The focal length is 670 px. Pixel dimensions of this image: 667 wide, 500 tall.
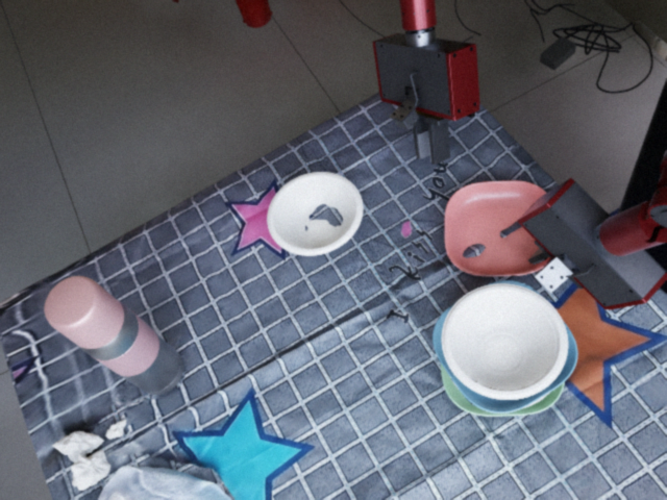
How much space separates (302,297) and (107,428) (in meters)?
0.313

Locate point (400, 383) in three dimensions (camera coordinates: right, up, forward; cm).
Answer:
(8.6, -17.1, 85.8)

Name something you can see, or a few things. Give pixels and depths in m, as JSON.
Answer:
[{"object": "white tissue paper", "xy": [97, 467], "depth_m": 0.853}, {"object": "white bowl", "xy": [508, 327], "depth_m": 0.807}, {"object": "bottle", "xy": [159, 373], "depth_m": 0.863}]

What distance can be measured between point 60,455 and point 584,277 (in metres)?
0.700

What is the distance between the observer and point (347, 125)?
1.056m

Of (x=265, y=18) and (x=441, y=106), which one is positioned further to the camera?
(x=265, y=18)

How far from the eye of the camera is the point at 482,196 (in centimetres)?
95.2

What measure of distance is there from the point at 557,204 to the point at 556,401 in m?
0.234

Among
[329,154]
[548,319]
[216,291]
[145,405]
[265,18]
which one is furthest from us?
[265,18]

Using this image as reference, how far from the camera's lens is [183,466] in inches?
33.57

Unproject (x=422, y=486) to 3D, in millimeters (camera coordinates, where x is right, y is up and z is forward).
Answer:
(104, -277, 785)

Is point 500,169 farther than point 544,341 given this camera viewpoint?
Yes

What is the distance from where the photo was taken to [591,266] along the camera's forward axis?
2.419ft

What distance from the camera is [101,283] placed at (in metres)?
1.002

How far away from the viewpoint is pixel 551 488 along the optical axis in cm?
76.8

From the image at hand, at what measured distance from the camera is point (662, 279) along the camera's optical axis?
2.370 feet

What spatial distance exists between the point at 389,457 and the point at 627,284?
1.122 feet

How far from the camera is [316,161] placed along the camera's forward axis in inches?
40.62
